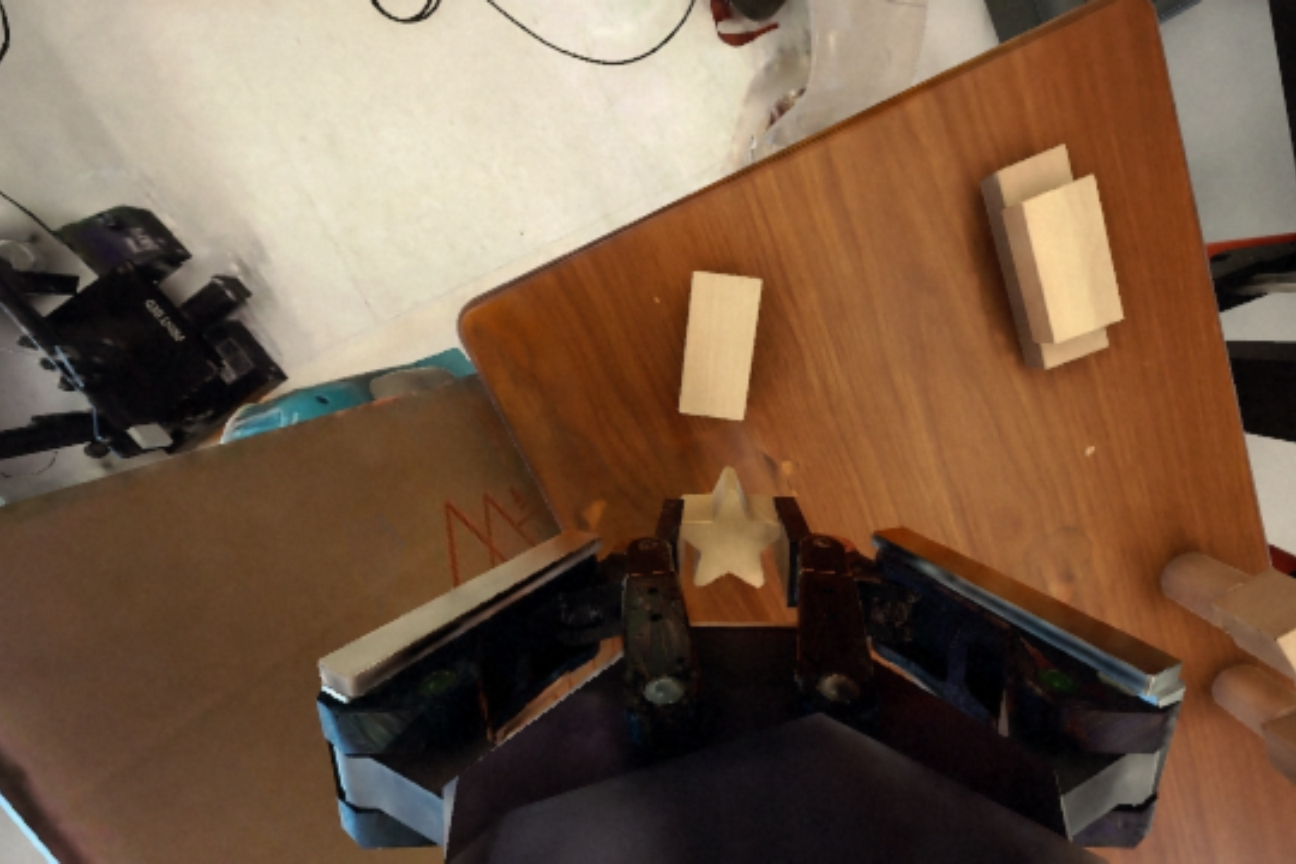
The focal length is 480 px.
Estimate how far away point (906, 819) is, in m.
0.033
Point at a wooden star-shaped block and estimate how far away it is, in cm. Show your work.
Position in the image: (718, 526)
Opposite edges: (730, 468), (730, 573)
Apparent size = 573 - 468 = 105 px
Actual size ≈ 3.5 cm
Distance = focal length · actual size / apparent size = 480 · 3.5 / 105 = 16.0 cm
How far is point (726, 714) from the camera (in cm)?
7.2
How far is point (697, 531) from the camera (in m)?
0.151
